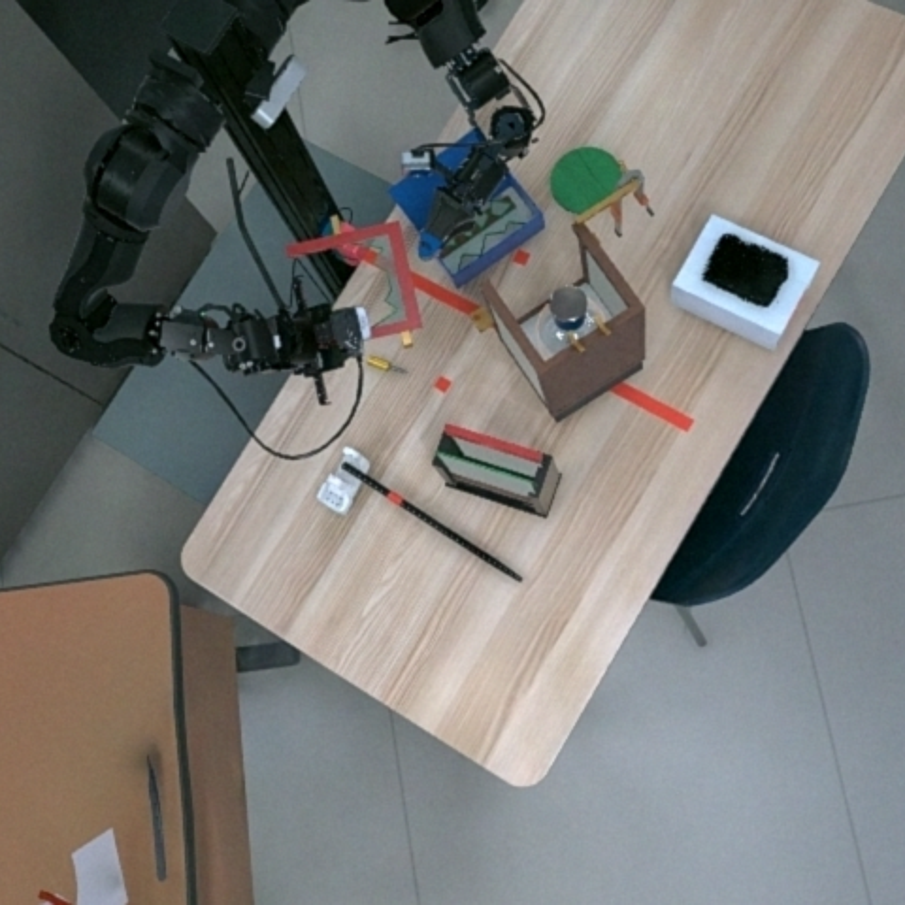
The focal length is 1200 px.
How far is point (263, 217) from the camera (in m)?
2.385
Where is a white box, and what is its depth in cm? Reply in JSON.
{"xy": [700, 300], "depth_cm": 159.5}
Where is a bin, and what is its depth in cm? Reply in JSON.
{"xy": [491, 253], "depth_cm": 169.6}
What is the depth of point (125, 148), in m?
1.292
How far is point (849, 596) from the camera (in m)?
2.218
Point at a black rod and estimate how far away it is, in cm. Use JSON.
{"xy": [427, 517], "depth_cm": 164.9}
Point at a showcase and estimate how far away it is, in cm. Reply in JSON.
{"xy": [591, 379], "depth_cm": 156.5}
